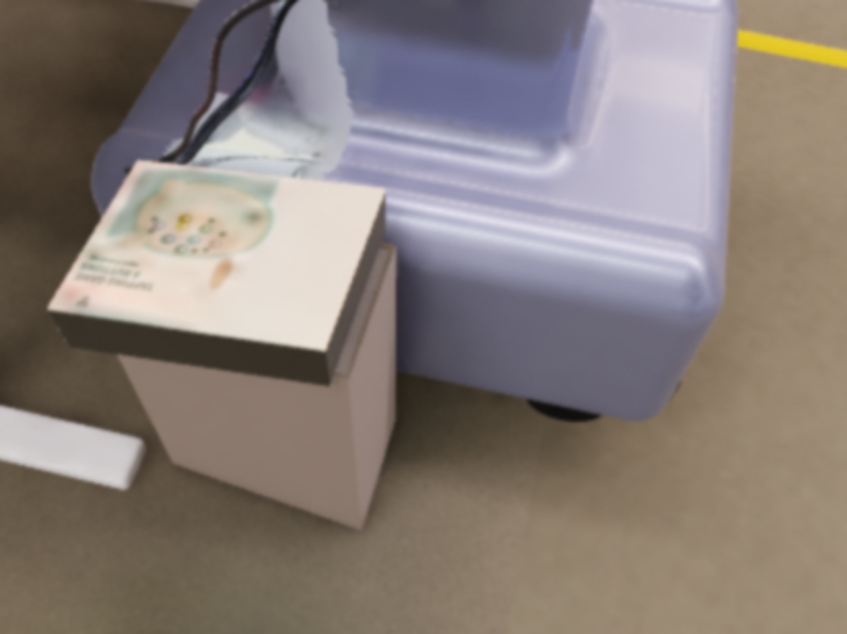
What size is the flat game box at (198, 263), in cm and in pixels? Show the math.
Real span ≈ 26.2 cm
Opposite edges: (84, 246), (364, 288)
Span in pixels = sqrt((364 - 84)^2 + (288 - 246)^2) = 283 px
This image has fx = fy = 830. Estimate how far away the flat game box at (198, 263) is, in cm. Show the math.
Distance = focal length * real span / span in pixels = 830 * 26.2 / 283 = 76.8 cm
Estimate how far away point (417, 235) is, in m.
0.874
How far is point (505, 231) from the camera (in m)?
0.859
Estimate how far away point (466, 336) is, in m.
0.974
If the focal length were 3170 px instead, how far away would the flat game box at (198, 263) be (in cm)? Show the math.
Distance = focal length * real span / span in pixels = 3170 * 26.2 / 283 = 293.5 cm
